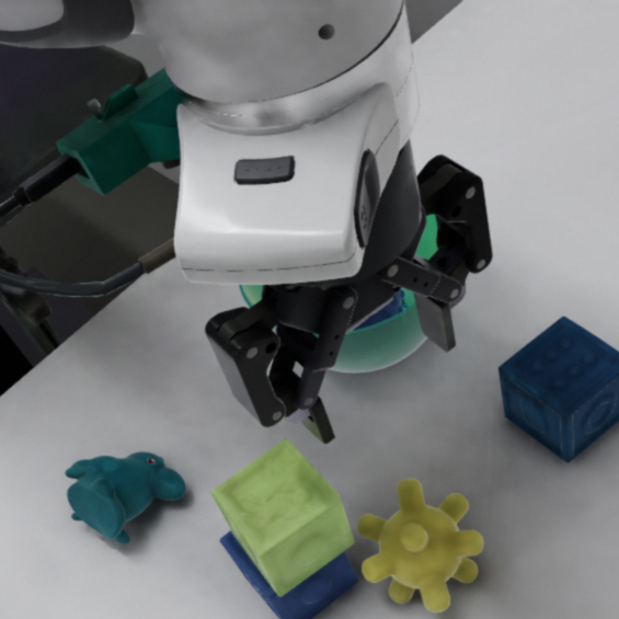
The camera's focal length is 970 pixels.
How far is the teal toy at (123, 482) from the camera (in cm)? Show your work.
Physical size ~ 6.9 cm
Endpoints: (81, 520), (156, 455)
Apparent size = sqrt((156 - 81)**2 + (520 - 455)**2) = 99 px
Depth = focal length * physical size / apparent size = 970 * 6.9 / 99 = 67.6 cm
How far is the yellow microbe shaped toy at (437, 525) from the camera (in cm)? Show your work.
Physical size ~ 6.5 cm
Endpoints: (391, 576), (464, 497)
Apparent size = sqrt((464 - 391)**2 + (576 - 497)**2) = 108 px
Depth = focal length * physical size / apparent size = 970 * 6.5 / 108 = 58.4 cm
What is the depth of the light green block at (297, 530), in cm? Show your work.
Physical size ~ 7.3 cm
Endpoints: (249, 464), (323, 566)
Apparent size = sqrt((323 - 249)**2 + (566 - 464)**2) = 126 px
Depth = focal length * physical size / apparent size = 970 * 7.3 / 126 = 56.2 cm
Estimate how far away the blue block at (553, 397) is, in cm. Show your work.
Physical size ~ 7.8 cm
Endpoints: (519, 427), (613, 347)
Apparent size = sqrt((613 - 519)**2 + (427 - 347)**2) = 123 px
Depth = focal length * physical size / apparent size = 970 * 7.8 / 123 = 61.5 cm
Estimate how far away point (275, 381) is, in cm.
47.0
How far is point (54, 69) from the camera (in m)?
0.863
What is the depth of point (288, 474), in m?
0.535
